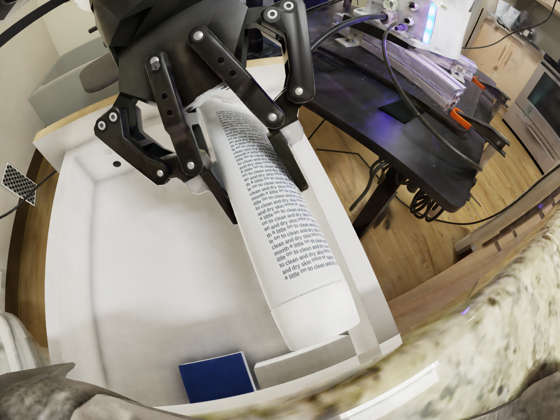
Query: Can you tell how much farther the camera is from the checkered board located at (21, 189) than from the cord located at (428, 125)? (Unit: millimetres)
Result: 649 mm.
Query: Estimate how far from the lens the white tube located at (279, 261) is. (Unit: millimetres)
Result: Its depth is about 102 mm.
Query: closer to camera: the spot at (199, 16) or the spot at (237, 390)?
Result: Closer: the spot at (199, 16)
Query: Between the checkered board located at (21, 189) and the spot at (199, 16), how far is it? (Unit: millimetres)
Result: Somewhere around 1740 mm.
